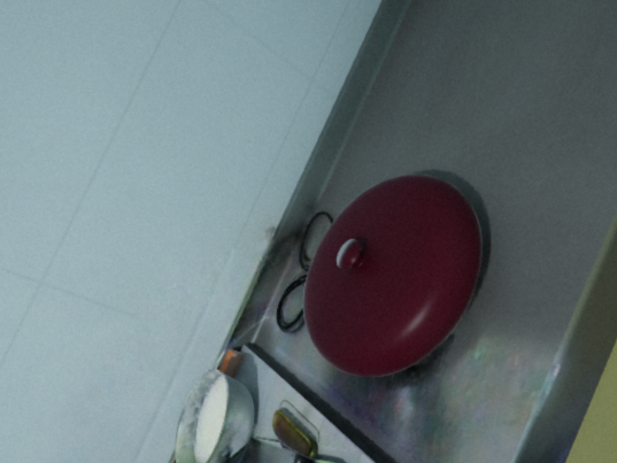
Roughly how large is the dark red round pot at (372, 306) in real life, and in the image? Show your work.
True span ≈ 27.1 cm
Edge pixels: (345, 372), (441, 179)
Span in the image = √((441 − 345)² + (372 − 179)²) = 216 px
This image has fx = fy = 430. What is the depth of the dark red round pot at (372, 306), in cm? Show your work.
Depth = focal length × true span / span in the image = 430 × 27.1 / 216 = 53.9 cm
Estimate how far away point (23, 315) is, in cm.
75.3
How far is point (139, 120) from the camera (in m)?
0.79
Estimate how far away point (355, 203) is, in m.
0.65
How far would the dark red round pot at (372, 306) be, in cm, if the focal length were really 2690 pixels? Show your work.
Depth = focal length × true span / span in the image = 2690 × 27.1 / 216 = 337.5 cm
